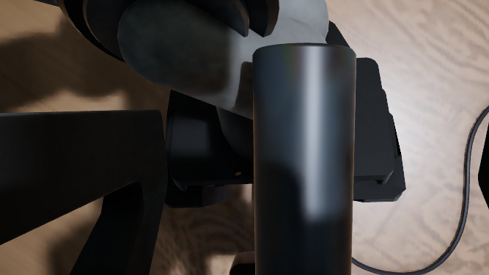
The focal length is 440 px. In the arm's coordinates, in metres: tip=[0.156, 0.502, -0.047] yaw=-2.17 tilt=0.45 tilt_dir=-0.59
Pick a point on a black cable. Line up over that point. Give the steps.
Black cable: pixel (485, 114)
Where the gripper would land: (316, 144)
Offset right in the image ≈ 0.165 m
Offset up in the image ≈ 0.022 m
Image right, in the arm's axes = (cos(yaw), sin(yaw)) = (cos(-2.17), sin(-2.17)) = (-0.564, -0.826)
Image up, in the arm's axes = (-sin(yaw), cos(yaw)) = (0.826, -0.564)
Move = offset right × image right + offset up × image up = 0.165 × (-0.564, -0.826) + 0.022 × (0.826, -0.564) = (-0.075, -0.149) m
New position = tip + move = (0.156, 0.502) + (-0.075, -0.149) = (0.081, 0.353) m
Distance to move = √((-0.075)² + (-0.149)²) = 0.167 m
Lined up already (within 0.02 m)? 0.167 ≥ 0.02, so no
